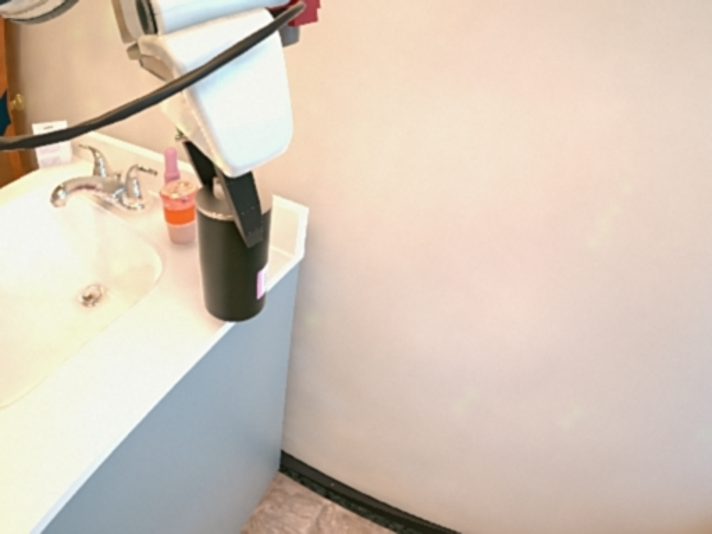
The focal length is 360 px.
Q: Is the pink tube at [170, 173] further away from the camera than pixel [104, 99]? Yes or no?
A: no
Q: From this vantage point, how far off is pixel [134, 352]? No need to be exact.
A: 28 cm
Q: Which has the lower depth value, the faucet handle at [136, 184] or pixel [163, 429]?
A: pixel [163, 429]
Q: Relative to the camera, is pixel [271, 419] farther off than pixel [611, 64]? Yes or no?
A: yes
